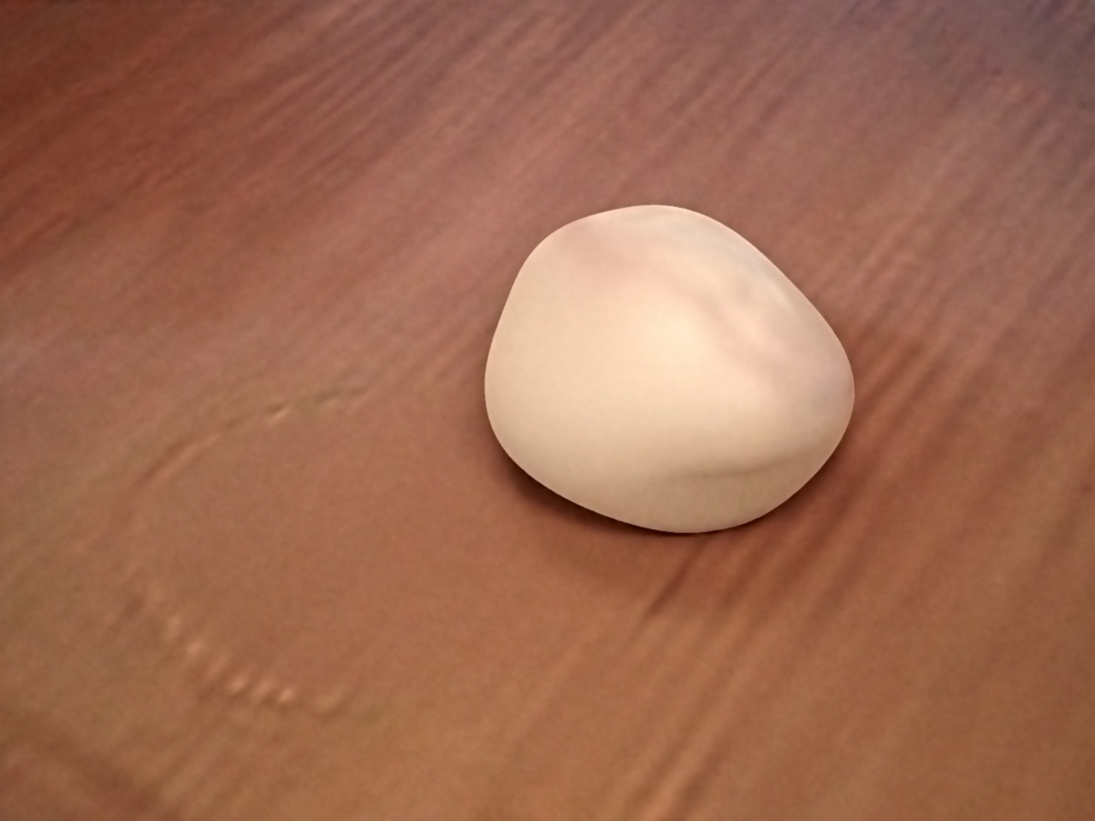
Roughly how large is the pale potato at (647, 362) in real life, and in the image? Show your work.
Real size ≈ 4.9 cm
Edge pixels: (509, 293), (831, 454)
Size in the image = √((831 - 509)² + (454 - 293)²) = 360 px
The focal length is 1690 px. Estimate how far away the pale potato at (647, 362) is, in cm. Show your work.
Depth = focal length × real size / size in the image = 1690 × 4.9 / 360 = 23.0 cm
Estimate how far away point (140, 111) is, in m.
0.33
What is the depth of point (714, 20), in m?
0.33
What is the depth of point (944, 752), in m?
0.21
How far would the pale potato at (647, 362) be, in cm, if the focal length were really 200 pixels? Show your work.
Depth = focal length × real size / size in the image = 200 × 4.9 / 360 = 2.7 cm
